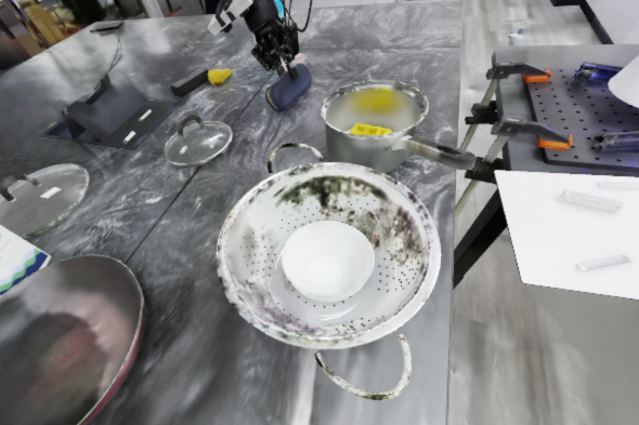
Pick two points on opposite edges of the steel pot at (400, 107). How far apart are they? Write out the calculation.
Real span ~ 16.0 cm
Edge pixels: (395, 81), (399, 165)
Apparent span = sqrt((399 - 395)**2 + (165 - 81)**2) = 84 px
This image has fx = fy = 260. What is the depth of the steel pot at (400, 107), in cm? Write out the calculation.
Depth = focal length * real span / apparent span = 260 * 16.0 / 84 = 49.5 cm
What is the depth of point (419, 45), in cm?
76.0
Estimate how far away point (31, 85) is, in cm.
103.9
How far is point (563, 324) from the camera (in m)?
1.23
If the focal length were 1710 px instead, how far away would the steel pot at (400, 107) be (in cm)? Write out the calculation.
Depth = focal length * real span / apparent span = 1710 * 16.0 / 84 = 325.7 cm
